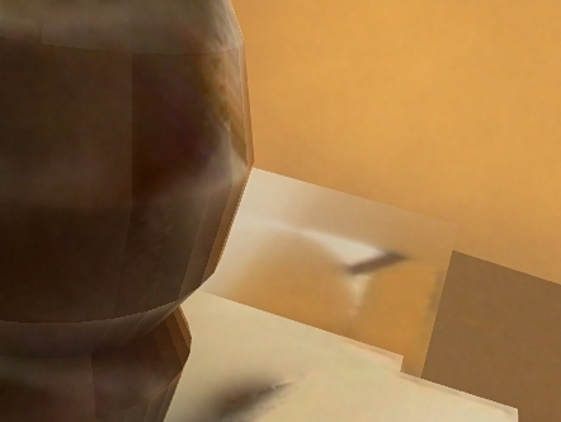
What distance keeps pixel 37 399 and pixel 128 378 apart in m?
0.019

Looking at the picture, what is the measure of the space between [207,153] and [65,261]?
3.1 centimetres

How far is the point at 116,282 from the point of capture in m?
0.127

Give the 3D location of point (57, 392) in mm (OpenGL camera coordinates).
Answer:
(-45, -37, -142)

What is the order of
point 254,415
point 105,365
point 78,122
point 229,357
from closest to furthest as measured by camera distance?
1. point 78,122
2. point 105,365
3. point 254,415
4. point 229,357

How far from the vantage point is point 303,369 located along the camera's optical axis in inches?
8.99

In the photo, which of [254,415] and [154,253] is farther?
[254,415]

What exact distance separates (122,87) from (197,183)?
2.3 cm

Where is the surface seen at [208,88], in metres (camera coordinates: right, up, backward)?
(-0.013, 0.022, -0.126)

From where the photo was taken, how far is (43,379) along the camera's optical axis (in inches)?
5.56

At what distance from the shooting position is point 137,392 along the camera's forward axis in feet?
0.497

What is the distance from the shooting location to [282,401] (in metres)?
0.212

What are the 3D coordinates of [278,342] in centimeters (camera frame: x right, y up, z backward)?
(-0.1, -4.6, -24.0)

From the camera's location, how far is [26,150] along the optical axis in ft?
0.365

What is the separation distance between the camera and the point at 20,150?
0.364 ft

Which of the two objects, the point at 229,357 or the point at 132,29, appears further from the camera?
the point at 229,357

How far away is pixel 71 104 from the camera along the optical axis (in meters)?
0.112

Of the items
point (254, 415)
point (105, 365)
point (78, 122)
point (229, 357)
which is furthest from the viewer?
point (229, 357)

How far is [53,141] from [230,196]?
3.9cm

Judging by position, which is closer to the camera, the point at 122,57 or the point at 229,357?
the point at 122,57

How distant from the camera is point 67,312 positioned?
0.127 metres
